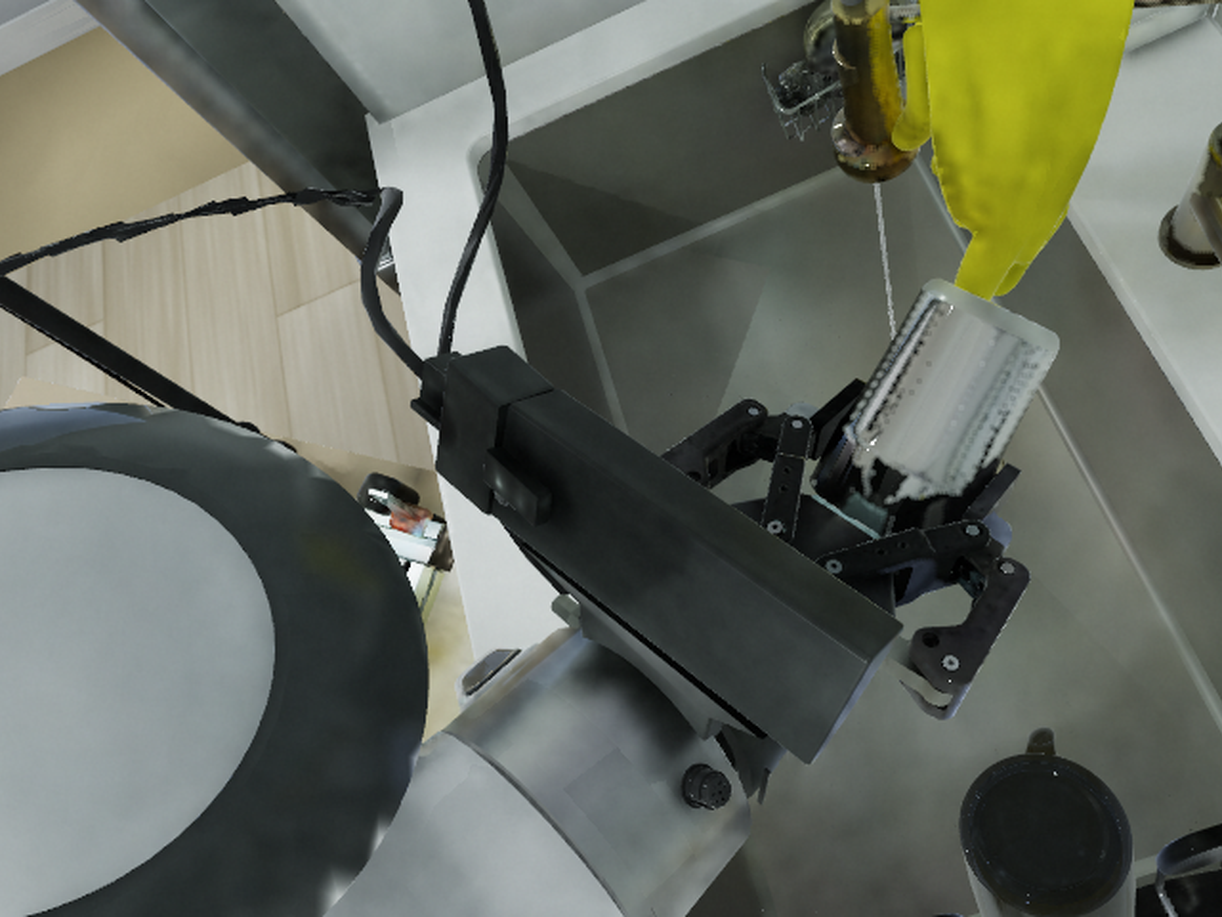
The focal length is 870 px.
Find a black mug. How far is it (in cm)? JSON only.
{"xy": [1083, 866], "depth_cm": 33.5}
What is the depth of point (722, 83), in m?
0.78
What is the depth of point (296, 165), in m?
0.85
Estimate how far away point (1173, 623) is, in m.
0.70
